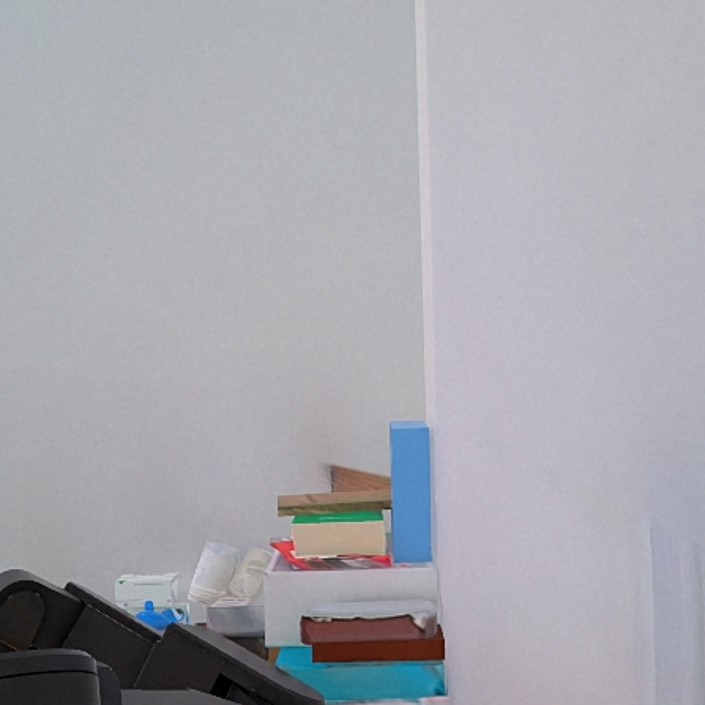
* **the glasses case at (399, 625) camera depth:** 1060 mm
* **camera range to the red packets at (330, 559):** 1138 mm
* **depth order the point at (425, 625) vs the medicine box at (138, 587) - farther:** the medicine box at (138, 587)
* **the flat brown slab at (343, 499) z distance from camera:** 1261 mm
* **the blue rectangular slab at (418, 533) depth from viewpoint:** 1169 mm
